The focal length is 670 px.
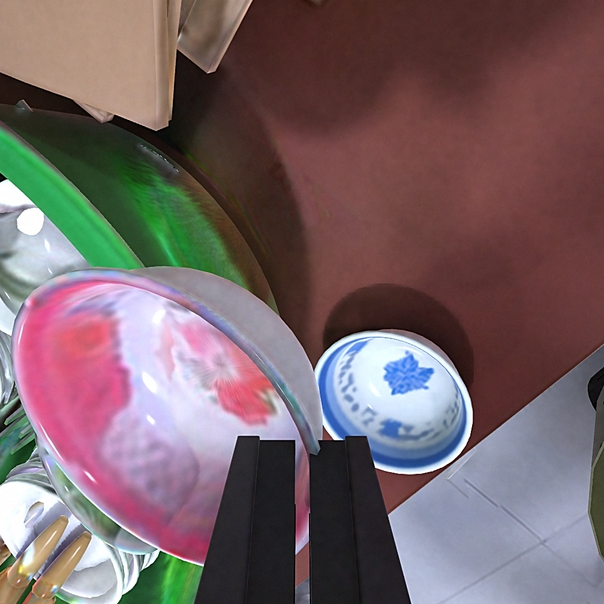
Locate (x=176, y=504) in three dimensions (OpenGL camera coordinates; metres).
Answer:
(-0.035, -0.056, -0.184)

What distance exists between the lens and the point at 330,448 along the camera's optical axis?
13.8cm

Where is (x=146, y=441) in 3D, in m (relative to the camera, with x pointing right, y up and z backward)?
(-0.045, -0.040, -0.192)

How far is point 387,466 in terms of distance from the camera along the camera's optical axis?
0.364 metres

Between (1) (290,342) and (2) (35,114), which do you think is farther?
(2) (35,114)

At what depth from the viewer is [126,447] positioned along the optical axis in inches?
7.45

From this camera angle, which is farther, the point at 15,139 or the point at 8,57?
the point at 15,139

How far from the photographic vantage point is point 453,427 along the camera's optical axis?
350 mm

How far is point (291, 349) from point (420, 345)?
0.604ft

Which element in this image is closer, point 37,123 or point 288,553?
point 288,553

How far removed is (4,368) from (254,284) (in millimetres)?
189

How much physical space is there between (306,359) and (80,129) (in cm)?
21.7

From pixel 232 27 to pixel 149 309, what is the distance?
0.104 m

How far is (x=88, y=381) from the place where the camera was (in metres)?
0.184

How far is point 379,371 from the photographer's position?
37.5 cm

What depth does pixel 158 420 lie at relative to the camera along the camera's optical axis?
19.4 centimetres

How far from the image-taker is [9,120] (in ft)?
0.919
